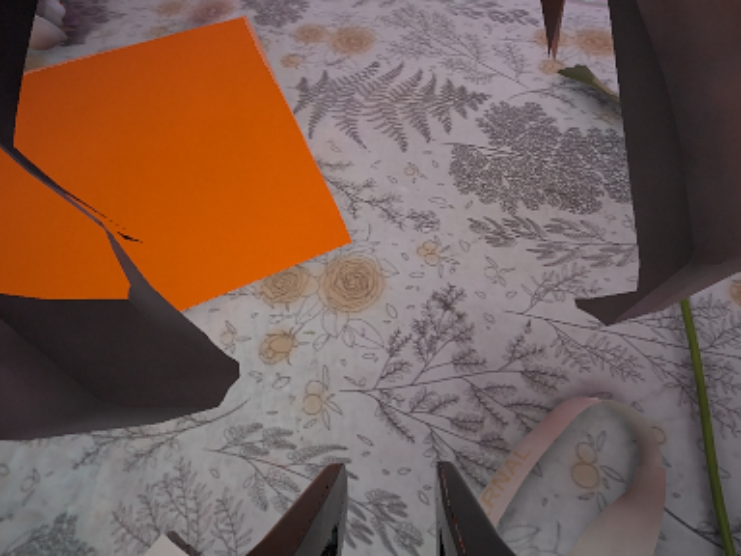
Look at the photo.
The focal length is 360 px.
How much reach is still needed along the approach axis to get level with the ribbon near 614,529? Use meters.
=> 0.044
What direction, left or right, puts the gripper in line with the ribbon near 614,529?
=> right
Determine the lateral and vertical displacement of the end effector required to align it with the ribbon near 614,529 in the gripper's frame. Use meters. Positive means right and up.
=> [0.095, -0.069]
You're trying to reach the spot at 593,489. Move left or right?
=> right
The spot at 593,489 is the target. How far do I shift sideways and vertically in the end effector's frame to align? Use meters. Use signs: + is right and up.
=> [0.092, -0.063]
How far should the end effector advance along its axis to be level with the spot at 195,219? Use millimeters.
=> 163
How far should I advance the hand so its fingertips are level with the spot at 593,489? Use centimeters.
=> 5.9
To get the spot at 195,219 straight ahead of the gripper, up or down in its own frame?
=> up
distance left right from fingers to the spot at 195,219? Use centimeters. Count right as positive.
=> -13.8
